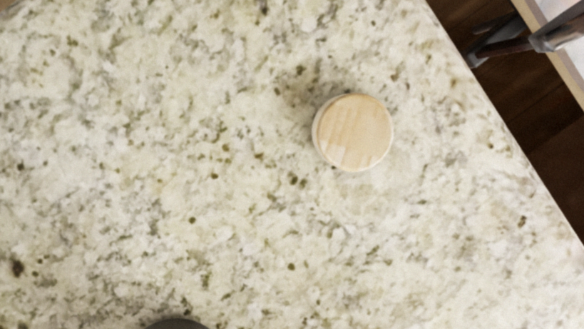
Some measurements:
Report the depth value at pixel column 314, row 218. Reply in plain English.
Answer:
That's 378 millimetres.
Report the depth value at pixel column 446, row 11. Reply in plain English.
Answer:
That's 1312 millimetres.
Report the depth value at pixel column 270, row 119. Reply in plain English.
Answer:
That's 368 millimetres.
